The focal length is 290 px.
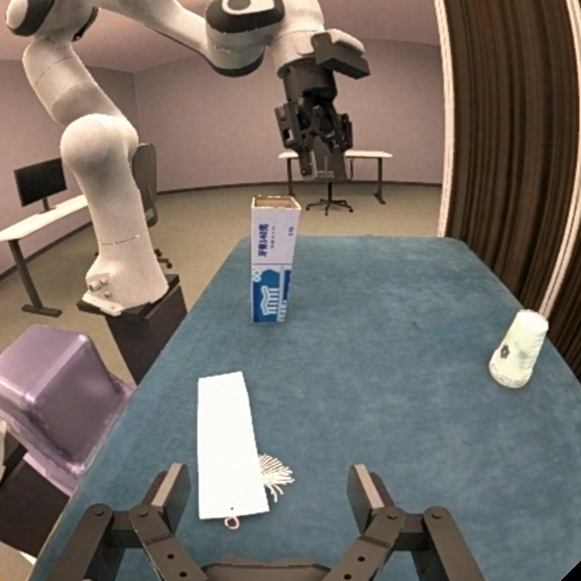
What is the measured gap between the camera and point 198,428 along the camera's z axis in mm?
321

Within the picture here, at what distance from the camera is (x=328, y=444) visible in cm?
30.2

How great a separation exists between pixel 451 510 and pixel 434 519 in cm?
21.3

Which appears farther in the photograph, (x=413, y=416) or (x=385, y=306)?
(x=385, y=306)

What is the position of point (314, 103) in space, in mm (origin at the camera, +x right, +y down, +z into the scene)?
(36, -252, 337)

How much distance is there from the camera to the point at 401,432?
1.000ft

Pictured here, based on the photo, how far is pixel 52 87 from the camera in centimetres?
29.8

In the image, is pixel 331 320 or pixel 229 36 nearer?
pixel 229 36

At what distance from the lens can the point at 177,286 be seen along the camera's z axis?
0.645 metres

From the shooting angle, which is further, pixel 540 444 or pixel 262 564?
pixel 540 444

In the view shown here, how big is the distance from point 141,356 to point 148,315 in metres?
0.132

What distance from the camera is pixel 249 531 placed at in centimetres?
21.3

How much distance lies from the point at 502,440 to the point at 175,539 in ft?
1.218

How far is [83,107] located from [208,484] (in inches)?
24.98

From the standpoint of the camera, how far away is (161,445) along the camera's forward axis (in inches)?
11.63

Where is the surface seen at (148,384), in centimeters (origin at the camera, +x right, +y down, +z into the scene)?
(-20.9, 14.3, 38.3)

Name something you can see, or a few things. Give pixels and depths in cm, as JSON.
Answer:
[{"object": "pale rectangular tag", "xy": [223, 447], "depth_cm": 29.9}]

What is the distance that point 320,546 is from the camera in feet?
0.652
